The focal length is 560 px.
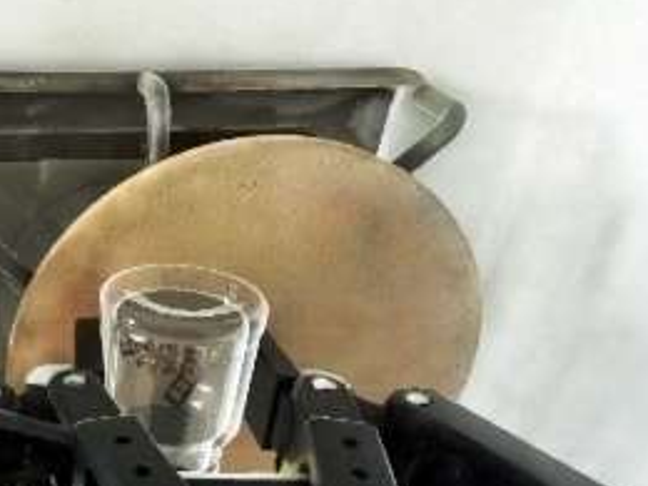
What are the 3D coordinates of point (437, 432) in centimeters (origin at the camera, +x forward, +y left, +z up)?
(12.7, -2.0, -3.9)

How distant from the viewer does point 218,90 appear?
230 mm

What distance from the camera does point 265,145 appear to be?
187mm

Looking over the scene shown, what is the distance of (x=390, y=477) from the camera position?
0.096 meters

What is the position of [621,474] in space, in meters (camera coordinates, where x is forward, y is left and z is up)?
(0.261, -0.102, -0.093)

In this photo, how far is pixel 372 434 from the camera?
0.107 meters

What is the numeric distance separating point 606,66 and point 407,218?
9.5 centimetres

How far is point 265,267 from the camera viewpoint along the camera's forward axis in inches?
7.91

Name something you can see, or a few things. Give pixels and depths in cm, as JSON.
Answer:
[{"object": "burner grate", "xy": [158, 145], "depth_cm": 18.4}]

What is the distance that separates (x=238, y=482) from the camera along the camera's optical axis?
0.094 metres

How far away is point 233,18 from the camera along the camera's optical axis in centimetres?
21.7

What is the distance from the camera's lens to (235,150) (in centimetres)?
18.4
